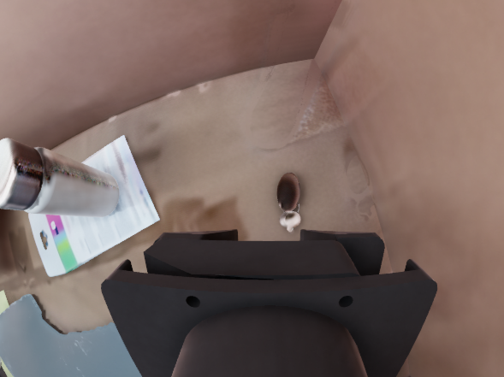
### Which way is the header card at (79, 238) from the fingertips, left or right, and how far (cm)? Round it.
28 centimeters to the left, roughly.

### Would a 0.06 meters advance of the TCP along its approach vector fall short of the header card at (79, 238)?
yep

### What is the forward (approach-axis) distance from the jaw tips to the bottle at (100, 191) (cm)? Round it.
The bottle at (100, 191): 9 centimeters.

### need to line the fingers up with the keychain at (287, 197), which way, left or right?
Right, I think.

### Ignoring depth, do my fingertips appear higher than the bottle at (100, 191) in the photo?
Nope.

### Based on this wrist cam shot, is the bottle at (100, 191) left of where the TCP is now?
yep

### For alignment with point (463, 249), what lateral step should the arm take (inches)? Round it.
About 8 inches to the right.

